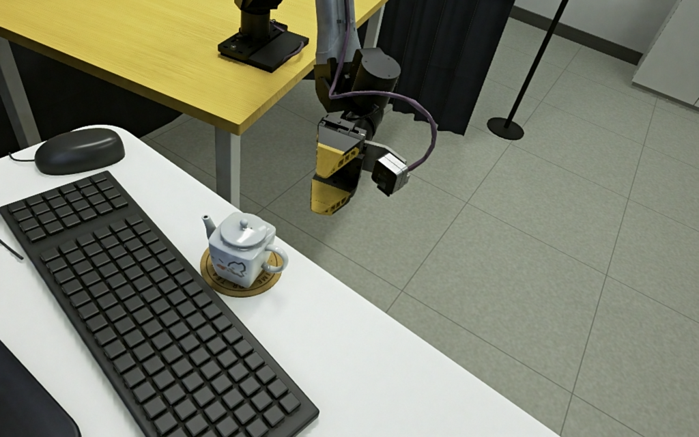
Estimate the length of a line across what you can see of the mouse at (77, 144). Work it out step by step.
True span ≈ 6.2 cm
Edges: (74, 130), (83, 172)
Span in pixels = √((83 - 74)² + (172 - 130)²) = 43 px
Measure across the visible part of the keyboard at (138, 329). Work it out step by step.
True span ≈ 13.8 cm
Edges: (98, 365), (200, 275)
Span in pixels = √((200 - 98)² + (365 - 275)²) = 136 px
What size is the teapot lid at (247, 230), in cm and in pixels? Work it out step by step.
True span ≈ 5.1 cm
Edges: (219, 230), (266, 230)
Span in pixels = 266 - 219 = 47 px
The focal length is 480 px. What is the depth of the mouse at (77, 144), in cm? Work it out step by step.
Distance = focal length × true span / span in pixels = 480 × 6.2 / 43 = 69.2 cm
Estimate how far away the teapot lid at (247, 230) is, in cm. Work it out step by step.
Distance = focal length × true span / span in pixels = 480 × 5.1 / 47 = 52.1 cm
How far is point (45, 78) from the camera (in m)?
1.515
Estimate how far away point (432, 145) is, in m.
0.676
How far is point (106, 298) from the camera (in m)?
0.509
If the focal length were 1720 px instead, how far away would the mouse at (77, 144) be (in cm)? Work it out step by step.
Distance = focal length × true span / span in pixels = 1720 × 6.2 / 43 = 248.0 cm
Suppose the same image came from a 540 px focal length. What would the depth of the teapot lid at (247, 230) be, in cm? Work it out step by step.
Distance = focal length × true span / span in pixels = 540 × 5.1 / 47 = 58.6 cm
